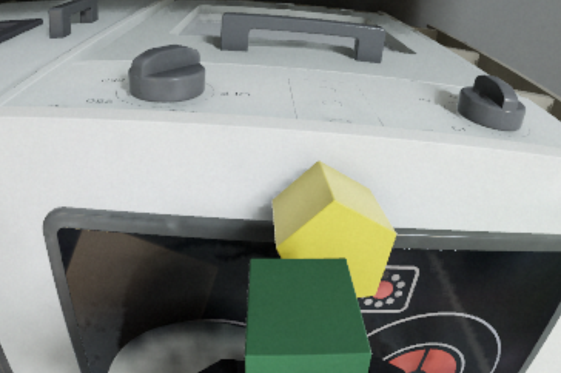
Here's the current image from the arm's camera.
**How far should the jaws open to grab the oven knob at pixel (179, 70)?**
The oven knob at pixel (179, 70): about 0.037 m.

**How far is the oven knob at pixel (179, 70) from me, looking through this camera?**
About 0.218 m.

**Looking at this photo, what's the depth of the oven door at pixel (344, 50)?**
Approximately 0.356 m.

